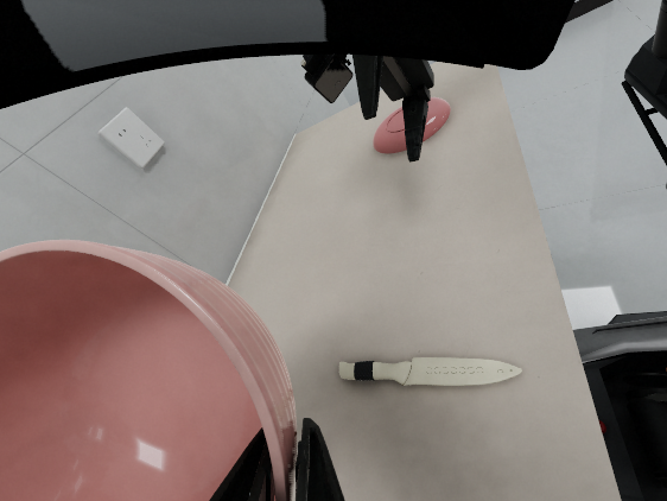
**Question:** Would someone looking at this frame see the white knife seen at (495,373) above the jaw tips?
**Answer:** yes

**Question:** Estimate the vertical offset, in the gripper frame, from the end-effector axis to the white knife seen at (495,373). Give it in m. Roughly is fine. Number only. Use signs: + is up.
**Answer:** -0.06

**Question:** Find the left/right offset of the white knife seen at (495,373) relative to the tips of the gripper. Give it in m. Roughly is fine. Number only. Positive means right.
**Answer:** +0.19

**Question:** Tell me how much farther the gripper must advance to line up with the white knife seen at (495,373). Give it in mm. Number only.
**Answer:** 179

